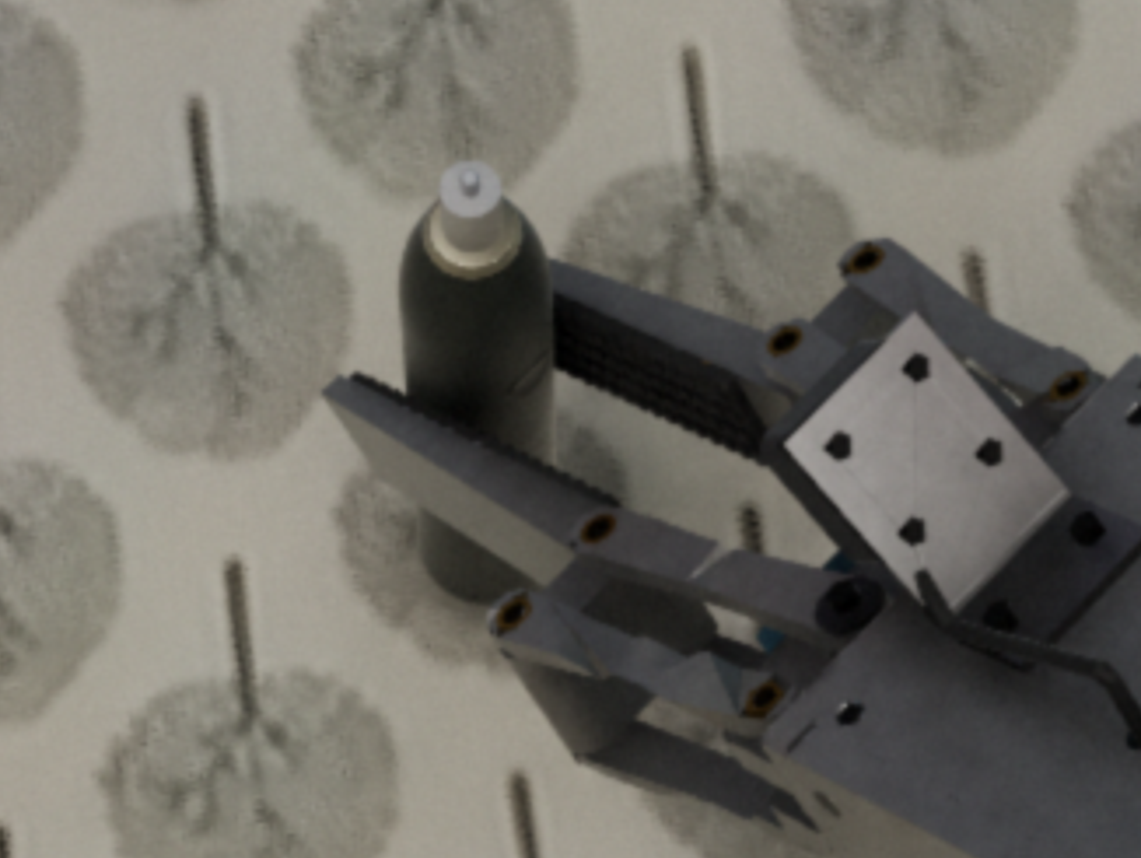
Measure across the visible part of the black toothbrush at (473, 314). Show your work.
Actual span ≈ 2.4 cm
Opposite edges: (399, 316), (552, 312)
Span in the image = √((552 − 399)² + (316 − 312)²) = 153 px
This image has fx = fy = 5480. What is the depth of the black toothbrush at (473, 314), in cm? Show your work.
Depth = focal length × actual span ÷ span in the image = 5480 × 2.4 ÷ 153 = 86.0 cm
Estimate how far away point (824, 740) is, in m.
0.755
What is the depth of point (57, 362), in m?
0.981
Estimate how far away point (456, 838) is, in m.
0.944
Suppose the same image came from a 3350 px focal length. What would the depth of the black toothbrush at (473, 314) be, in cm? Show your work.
Depth = focal length × actual span ÷ span in the image = 3350 × 2.4 ÷ 153 = 52.5 cm
